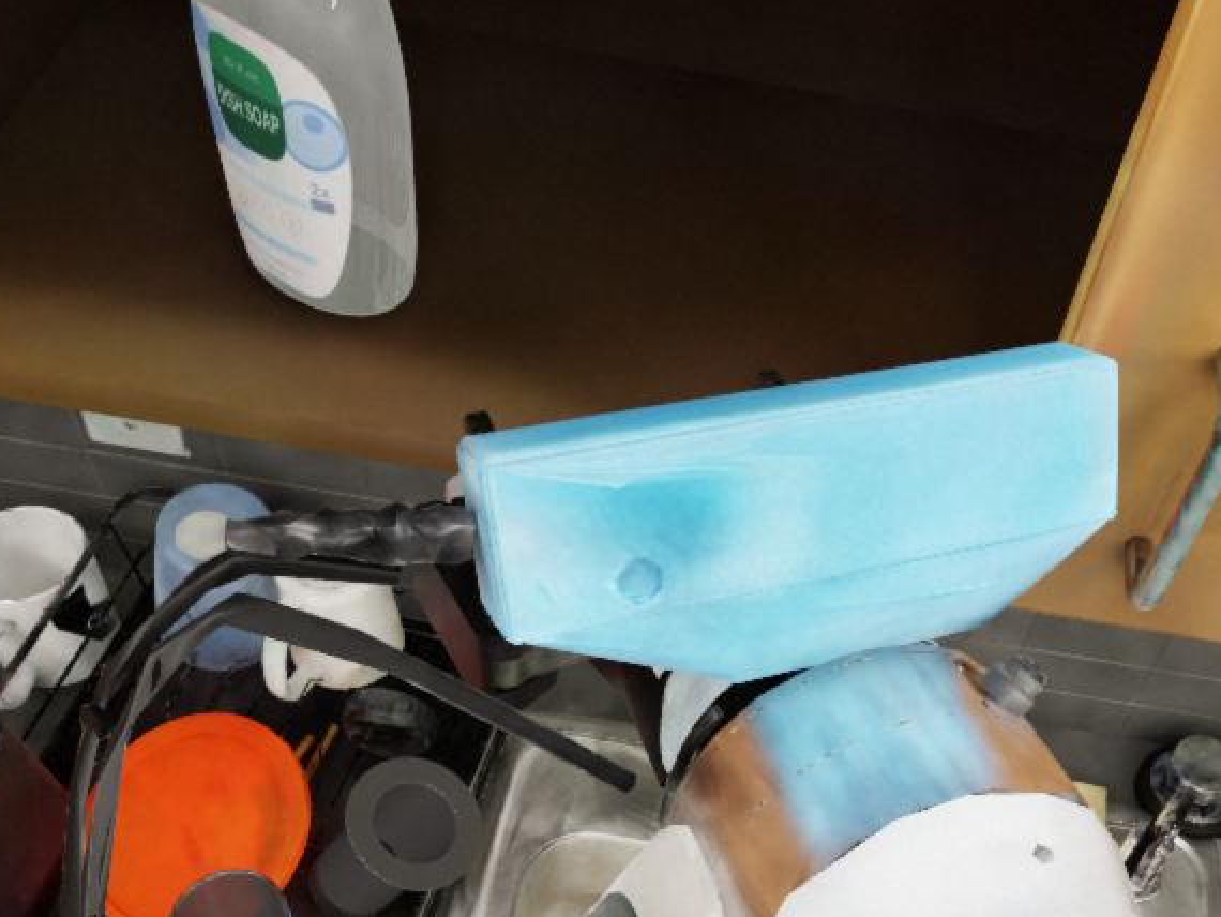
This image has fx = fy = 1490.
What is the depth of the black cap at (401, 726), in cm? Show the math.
Physical size ≈ 6.4 cm
Endpoints: (342, 711), (436, 735)
Size in pixels = √((436 - 342)² + (735 - 711)²) = 97 px
Distance = focal length · physical size / size in pixels = 1490 · 6.4 / 97 = 98.3 cm
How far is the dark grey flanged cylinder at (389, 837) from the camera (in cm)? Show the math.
Physical size ≈ 7.4 cm
Endpoints: (363, 776), (413, 891)
Size in pixels = √((413 - 363)² + (891 - 776)²) = 125 px
Distance = focal length · physical size / size in pixels = 1490 · 7.4 / 125 = 88.2 cm
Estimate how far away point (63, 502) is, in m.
1.088
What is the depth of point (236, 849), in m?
0.934
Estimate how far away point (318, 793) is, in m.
1.045
